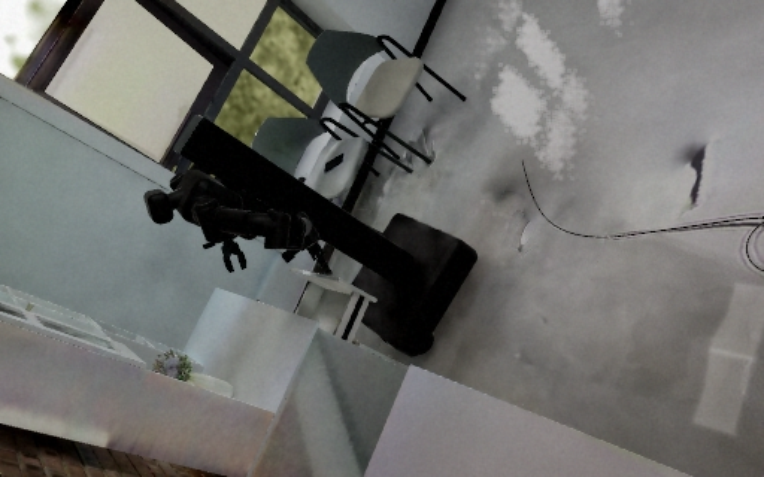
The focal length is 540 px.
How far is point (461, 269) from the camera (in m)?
2.519
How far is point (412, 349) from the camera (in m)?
2.500
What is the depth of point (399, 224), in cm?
284.3
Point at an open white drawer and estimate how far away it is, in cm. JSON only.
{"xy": [321, 294], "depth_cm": 249.9}
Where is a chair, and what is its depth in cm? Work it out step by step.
Location: (334, 61)
Endpoints: (355, 123), (412, 53)
Span in the image = sqrt((412 - 355)^2 + (123 - 53)^2) = 90 px
True span: about 53.8 cm
Depth = focal length * true span / span in the image = 540 * 53.8 / 90 = 322.8 cm
